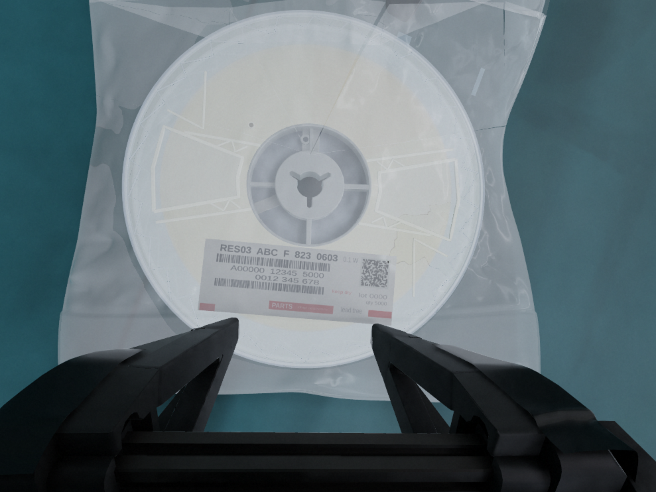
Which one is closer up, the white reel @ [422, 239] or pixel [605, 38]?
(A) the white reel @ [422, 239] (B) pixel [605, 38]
A
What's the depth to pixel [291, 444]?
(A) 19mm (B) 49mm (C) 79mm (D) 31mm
C
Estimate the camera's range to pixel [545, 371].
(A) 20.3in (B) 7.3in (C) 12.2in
B
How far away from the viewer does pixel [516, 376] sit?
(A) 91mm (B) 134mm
A
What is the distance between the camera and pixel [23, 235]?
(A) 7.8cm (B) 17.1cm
B
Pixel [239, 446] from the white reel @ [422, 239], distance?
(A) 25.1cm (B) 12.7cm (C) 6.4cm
B
